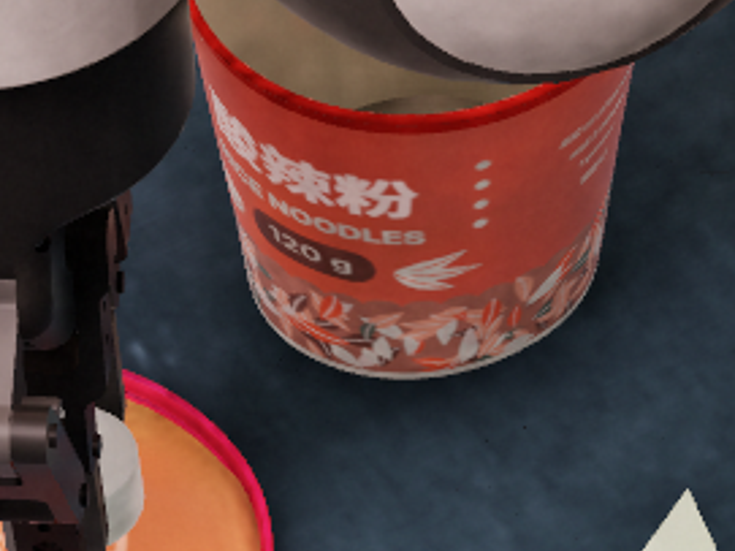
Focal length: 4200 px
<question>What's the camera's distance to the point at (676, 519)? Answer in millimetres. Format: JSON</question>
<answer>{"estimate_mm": 935}</answer>
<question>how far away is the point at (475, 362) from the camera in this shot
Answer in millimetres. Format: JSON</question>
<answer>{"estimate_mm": 1015}</answer>
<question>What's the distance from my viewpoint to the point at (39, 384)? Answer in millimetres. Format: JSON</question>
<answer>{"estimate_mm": 870}</answer>
